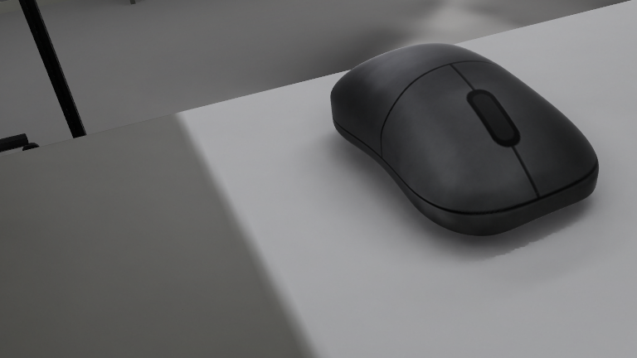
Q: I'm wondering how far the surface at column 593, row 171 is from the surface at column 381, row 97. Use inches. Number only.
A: 2.7
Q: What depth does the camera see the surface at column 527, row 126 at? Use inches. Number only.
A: 6.5
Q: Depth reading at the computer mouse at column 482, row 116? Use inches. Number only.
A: 6.5
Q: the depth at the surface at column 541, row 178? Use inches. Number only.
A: 6.2
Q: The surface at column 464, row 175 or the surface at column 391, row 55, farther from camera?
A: surface at column 391, row 55
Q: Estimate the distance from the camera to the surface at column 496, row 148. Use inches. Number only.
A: 6.3
